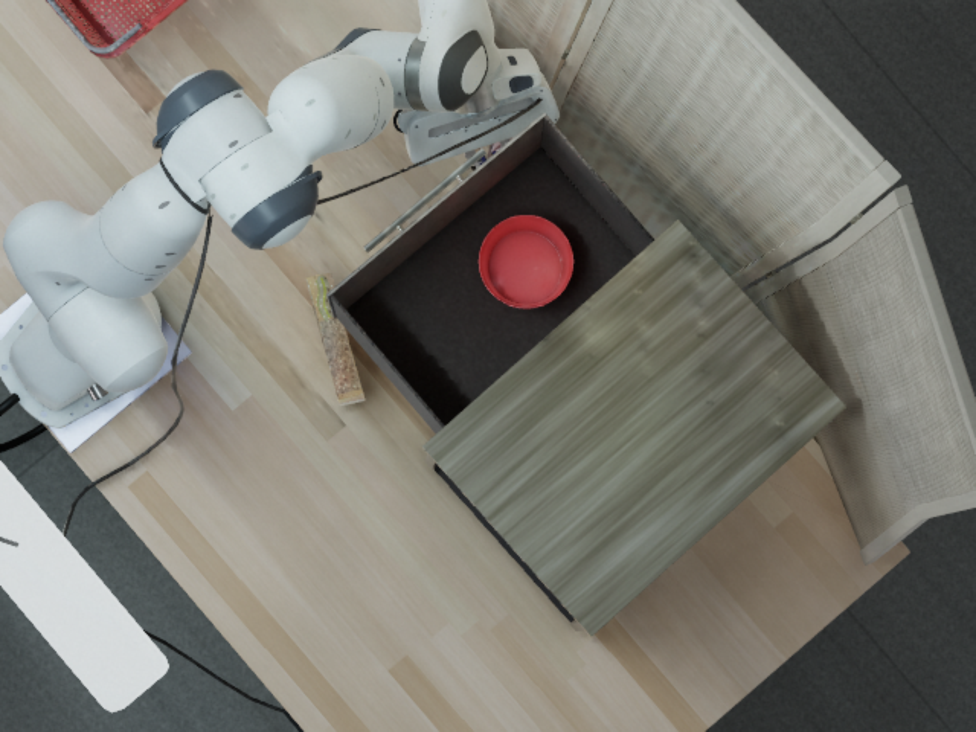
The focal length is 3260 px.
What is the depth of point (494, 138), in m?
4.19
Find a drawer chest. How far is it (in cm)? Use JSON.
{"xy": [633, 409], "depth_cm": 384.8}
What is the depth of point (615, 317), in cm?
385.6
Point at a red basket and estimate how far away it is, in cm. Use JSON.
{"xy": [118, 48], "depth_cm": 419.8}
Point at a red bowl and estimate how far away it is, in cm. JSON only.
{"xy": [539, 247], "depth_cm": 407.9}
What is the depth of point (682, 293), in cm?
386.1
